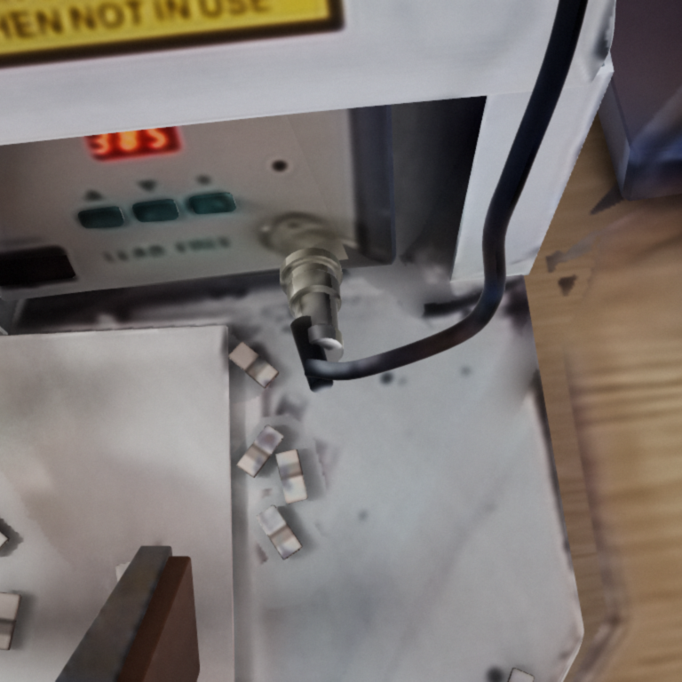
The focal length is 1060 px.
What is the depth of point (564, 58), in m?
0.183
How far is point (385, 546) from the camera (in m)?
0.314
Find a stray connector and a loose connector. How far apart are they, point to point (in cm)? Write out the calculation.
Stray connector: pixel (282, 537), depth ≈ 31.1 cm
Loose connector: pixel (2, 610), depth ≈ 30.0 cm
Difference across the image ≈ 8.0 cm
Depth difference = 31.1 - 30.0 = 1.1 cm
Total distance = √(difference across the image² + depth difference²) = √(8.0² + 1.1²) = 8.1 cm
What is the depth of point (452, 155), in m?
0.349
